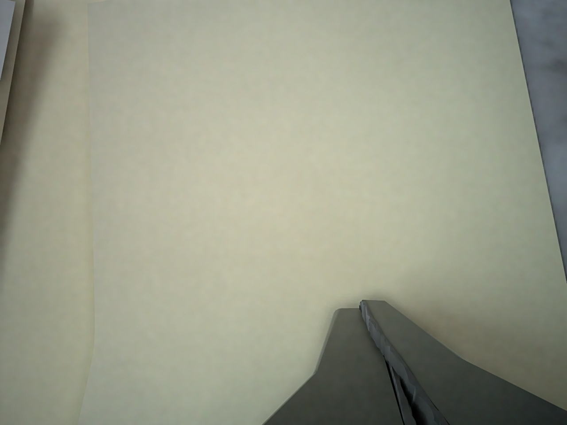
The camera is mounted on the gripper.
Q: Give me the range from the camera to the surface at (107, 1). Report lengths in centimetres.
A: Roughly 15 centimetres.
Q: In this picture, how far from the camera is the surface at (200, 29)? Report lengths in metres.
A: Somewhere near 0.14 metres.
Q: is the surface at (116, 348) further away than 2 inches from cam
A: Yes
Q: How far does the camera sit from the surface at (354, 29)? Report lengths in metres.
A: Looks like 0.14 metres.
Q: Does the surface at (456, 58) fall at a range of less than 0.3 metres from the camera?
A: Yes
